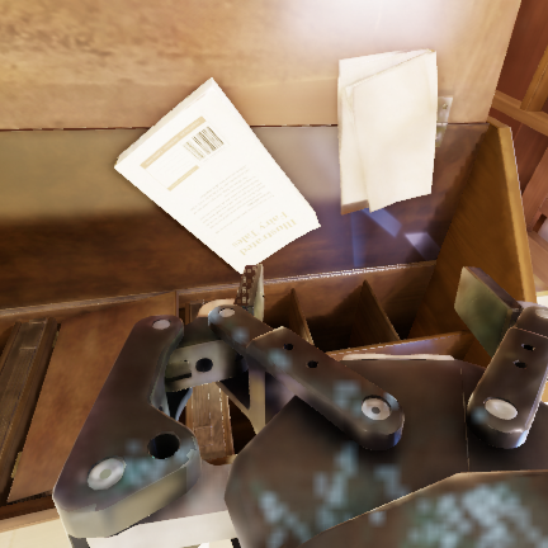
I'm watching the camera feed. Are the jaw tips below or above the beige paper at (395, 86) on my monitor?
Below
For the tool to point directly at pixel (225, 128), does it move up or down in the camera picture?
Up
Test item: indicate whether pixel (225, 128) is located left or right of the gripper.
Left
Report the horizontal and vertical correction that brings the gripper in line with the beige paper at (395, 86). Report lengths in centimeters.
7.9 centimeters to the right / 8.6 centimeters up
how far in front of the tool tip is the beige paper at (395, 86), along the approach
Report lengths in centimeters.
Approx. 28.0 centimeters
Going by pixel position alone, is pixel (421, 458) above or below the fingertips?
Below
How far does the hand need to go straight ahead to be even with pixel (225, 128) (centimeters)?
Approx. 22.9 centimeters
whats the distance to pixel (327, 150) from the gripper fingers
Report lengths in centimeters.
Approx. 29.7 centimeters
